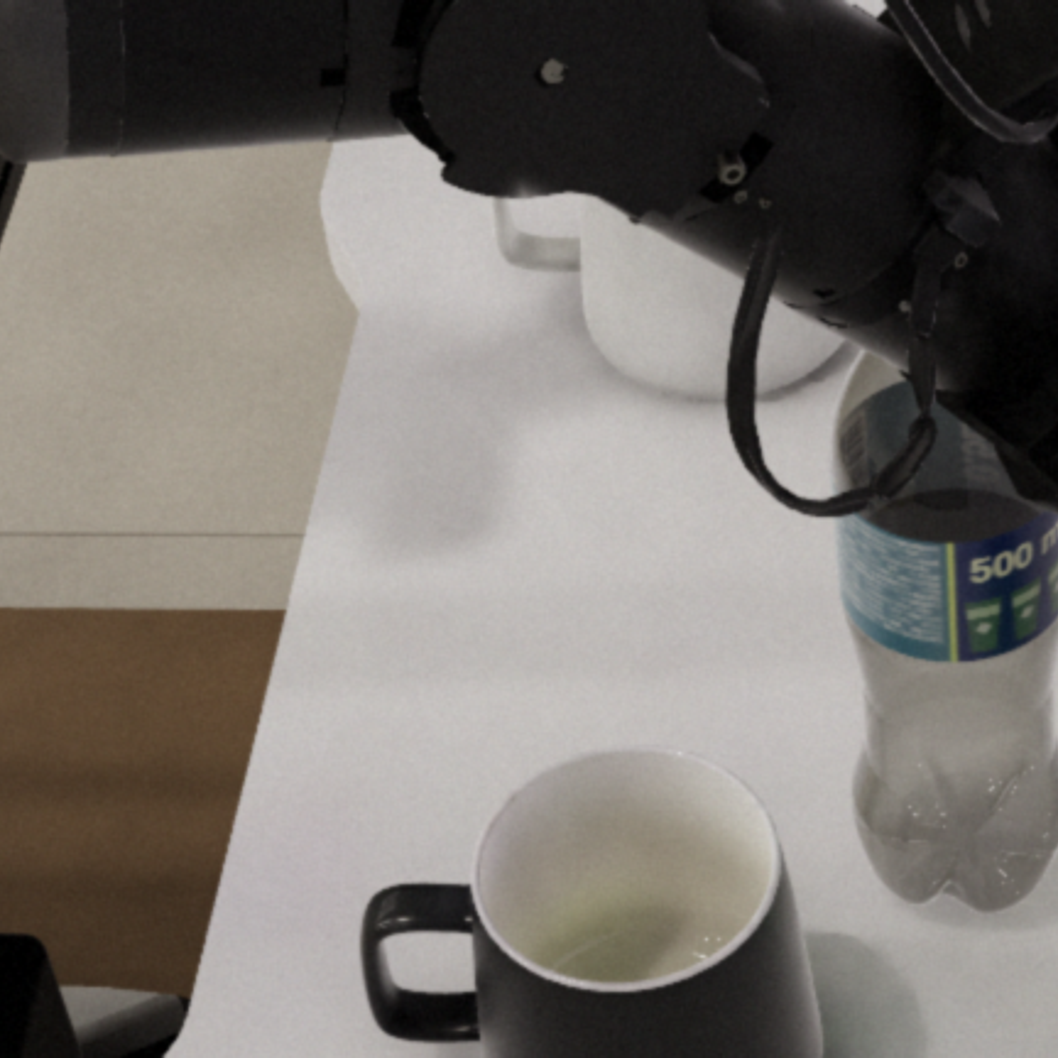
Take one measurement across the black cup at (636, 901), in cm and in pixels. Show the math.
True size ≈ 11.3 cm
Opposite edges: (369, 901), (795, 901)
Apparent size = 795 - 369 = 426 px
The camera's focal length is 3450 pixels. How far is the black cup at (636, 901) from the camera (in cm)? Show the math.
Depth = focal length * true size / apparent size = 3450 * 11.3 / 426 = 91.5 cm
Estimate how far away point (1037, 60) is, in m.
0.66
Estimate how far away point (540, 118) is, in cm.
61.6
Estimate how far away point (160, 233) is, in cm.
233.2
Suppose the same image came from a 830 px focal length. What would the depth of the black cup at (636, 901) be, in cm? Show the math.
Depth = focal length * true size / apparent size = 830 * 11.3 / 426 = 22.0 cm
